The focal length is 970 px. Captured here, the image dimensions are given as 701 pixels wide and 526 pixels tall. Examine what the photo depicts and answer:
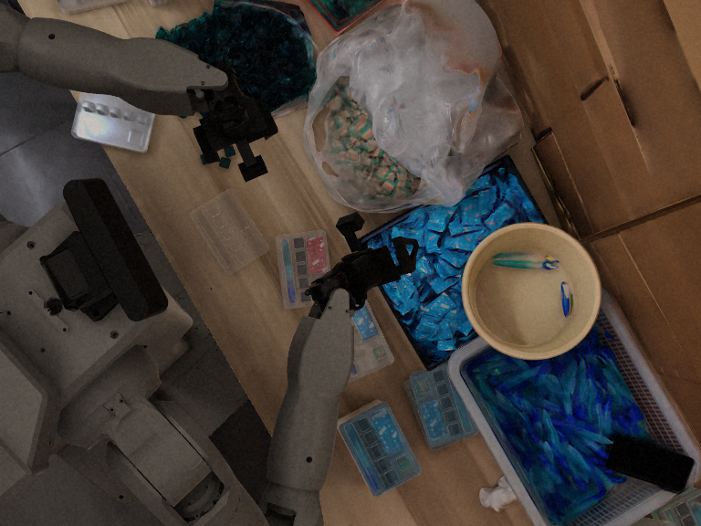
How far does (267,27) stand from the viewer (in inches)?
78.09

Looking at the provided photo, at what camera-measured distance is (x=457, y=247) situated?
75.22 inches

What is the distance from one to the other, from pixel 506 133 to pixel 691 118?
65.1cm

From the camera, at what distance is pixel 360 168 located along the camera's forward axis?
200.5 centimetres

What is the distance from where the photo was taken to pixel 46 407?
1.08 m

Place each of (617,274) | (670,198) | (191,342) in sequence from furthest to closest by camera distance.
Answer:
(191,342), (617,274), (670,198)

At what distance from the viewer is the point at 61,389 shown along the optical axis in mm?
1148

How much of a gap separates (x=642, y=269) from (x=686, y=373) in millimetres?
213

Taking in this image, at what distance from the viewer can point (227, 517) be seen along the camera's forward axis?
4.363 feet

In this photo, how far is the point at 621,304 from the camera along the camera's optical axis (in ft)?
6.17

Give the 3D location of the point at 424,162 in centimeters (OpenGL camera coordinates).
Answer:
(14.2, 19.3, -185.2)

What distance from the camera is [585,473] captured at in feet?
6.42

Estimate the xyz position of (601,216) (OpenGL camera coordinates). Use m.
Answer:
(0.469, 0.086, -1.805)

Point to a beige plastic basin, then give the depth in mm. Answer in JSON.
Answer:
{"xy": [517, 311], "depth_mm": 1880}

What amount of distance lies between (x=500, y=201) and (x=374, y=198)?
257 mm

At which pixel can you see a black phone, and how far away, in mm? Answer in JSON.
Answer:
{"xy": [681, 467], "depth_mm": 1872}

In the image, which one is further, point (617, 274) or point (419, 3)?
point (419, 3)

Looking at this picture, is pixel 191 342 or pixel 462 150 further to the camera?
pixel 191 342

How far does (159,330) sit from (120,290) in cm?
22.1
